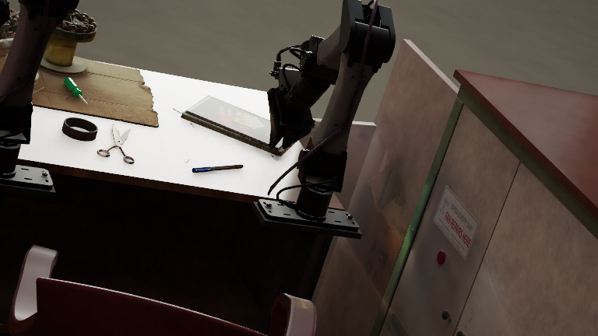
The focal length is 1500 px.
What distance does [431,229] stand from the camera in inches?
137.41

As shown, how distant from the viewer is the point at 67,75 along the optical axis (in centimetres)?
328.4

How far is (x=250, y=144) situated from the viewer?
3.240m

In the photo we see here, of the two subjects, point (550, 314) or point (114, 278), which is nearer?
point (550, 314)

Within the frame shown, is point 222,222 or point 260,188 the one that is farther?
point 222,222

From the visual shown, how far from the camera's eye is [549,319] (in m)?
2.997

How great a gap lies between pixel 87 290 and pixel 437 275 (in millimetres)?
1306

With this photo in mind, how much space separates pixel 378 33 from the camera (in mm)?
2783

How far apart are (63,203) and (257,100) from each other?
0.519m

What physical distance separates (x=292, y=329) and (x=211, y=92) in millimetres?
903

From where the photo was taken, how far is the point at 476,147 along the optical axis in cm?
335.3

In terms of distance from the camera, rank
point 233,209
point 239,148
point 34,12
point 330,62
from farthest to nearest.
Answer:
point 233,209
point 239,148
point 330,62
point 34,12

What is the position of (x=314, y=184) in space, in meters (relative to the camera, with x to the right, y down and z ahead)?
(0.031, 0.032, 2.863)

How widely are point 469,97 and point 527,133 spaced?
0.274 m

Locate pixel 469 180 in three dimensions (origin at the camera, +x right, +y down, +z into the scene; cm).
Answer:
(38.2, 2.7, 336.4)

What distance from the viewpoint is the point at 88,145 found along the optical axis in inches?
117.14

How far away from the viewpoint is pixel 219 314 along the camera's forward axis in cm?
327.2
